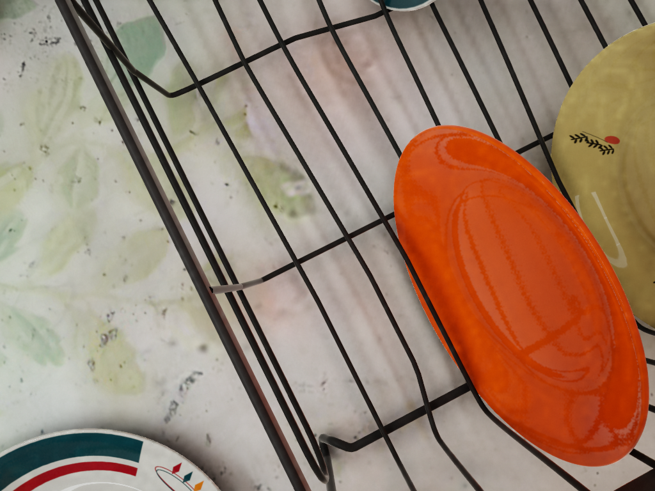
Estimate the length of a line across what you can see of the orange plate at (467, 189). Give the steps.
True size ≈ 14.2 cm
Opposite edges: (439, 125), (613, 463)
Size in the image = sqrt((613 - 439)^2 + (463 - 125)^2) = 380 px
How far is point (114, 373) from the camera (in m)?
0.305
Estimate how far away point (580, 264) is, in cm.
19.3
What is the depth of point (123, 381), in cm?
30.5
